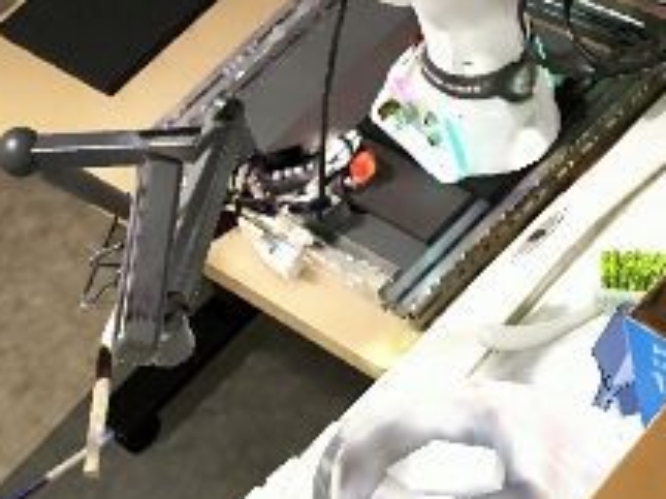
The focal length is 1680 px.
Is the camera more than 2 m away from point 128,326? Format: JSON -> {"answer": false}
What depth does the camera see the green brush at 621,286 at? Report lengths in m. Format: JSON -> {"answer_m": 1.63}
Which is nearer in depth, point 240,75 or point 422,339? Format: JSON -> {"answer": "point 422,339"}
